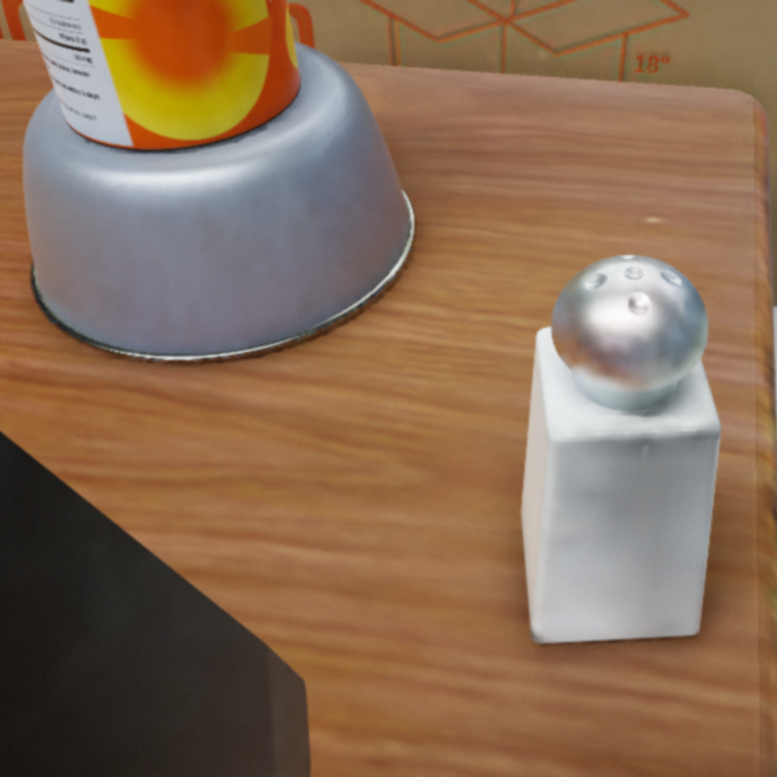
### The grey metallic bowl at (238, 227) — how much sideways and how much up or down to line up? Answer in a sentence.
Move 8.4 centimetres left and 3.6 centimetres up.

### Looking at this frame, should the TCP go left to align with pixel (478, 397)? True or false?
True.

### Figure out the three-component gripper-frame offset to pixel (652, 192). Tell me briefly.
Should be 3.4 centimetres right, 4.0 centimetres up and 23.8 centimetres forward.

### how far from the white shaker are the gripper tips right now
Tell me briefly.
Around 7.1 centimetres, I'd say.

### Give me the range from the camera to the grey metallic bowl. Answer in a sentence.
The camera is 24.7 centimetres from the grey metallic bowl.

